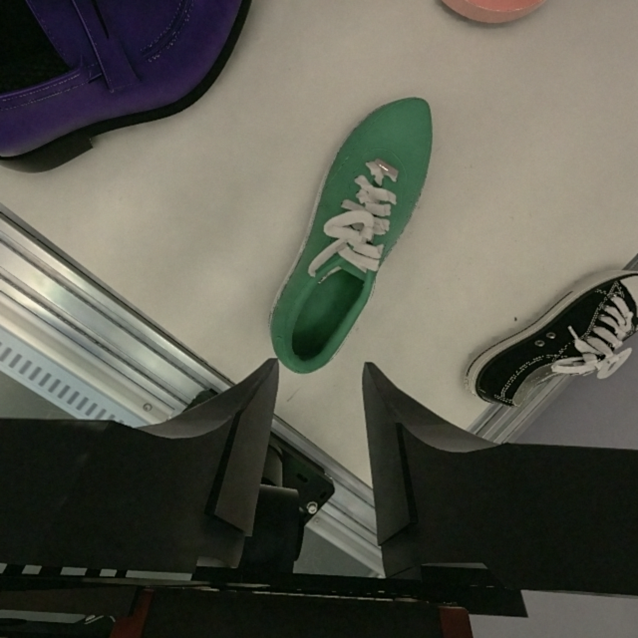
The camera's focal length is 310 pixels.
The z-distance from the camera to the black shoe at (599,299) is 35.3 centimetres.
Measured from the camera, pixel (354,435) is 38.8 centimetres away.
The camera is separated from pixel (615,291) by 35.3 centimetres.
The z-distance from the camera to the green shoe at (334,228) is 23.7 centimetres.
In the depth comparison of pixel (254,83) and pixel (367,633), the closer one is pixel (367,633).
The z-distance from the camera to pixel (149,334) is 33.6 centimetres.
